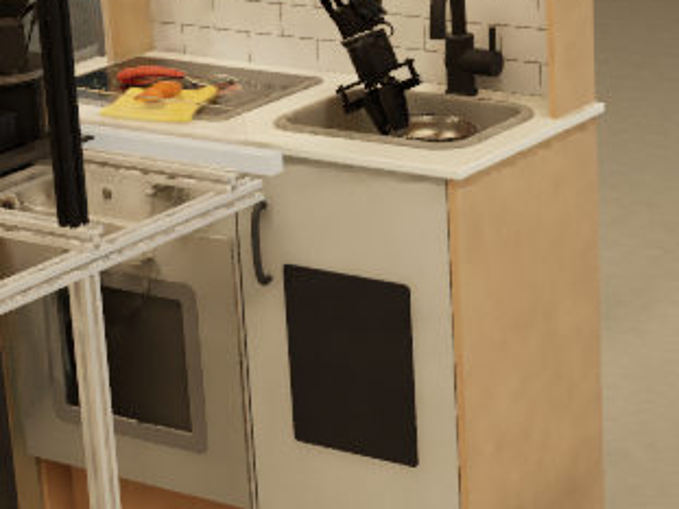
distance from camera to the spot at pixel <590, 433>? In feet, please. around 8.6 feet
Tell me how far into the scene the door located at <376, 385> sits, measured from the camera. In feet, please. around 8.1 feet
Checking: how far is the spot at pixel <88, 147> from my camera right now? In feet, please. around 7.7 feet
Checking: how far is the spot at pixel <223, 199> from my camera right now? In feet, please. around 7.3 feet
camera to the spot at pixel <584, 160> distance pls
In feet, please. around 8.3 feet
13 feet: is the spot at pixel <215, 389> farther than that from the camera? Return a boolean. false
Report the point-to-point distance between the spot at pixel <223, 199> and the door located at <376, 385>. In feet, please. around 1.1 feet
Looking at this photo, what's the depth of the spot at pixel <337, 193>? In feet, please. around 8.0 feet
